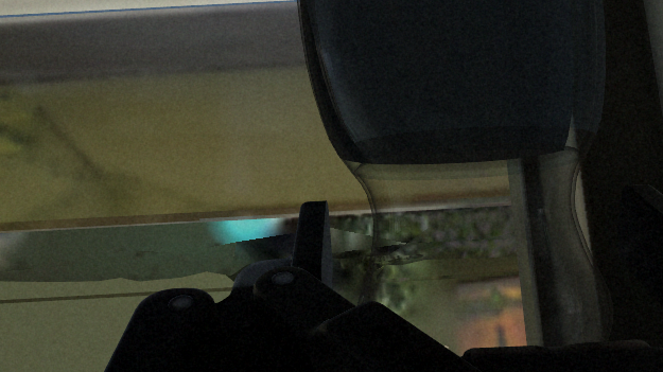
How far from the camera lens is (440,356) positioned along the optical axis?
0.085 m

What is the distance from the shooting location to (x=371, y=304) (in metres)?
0.098

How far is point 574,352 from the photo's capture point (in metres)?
0.095

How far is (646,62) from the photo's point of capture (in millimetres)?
227

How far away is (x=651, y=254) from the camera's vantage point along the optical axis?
0.470 ft

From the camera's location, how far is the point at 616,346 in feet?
0.316

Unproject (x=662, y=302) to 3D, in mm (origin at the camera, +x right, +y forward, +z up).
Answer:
(78, 140, -27)

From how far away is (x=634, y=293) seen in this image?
0.708 feet

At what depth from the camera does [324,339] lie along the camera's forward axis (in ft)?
0.311

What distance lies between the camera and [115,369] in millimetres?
95
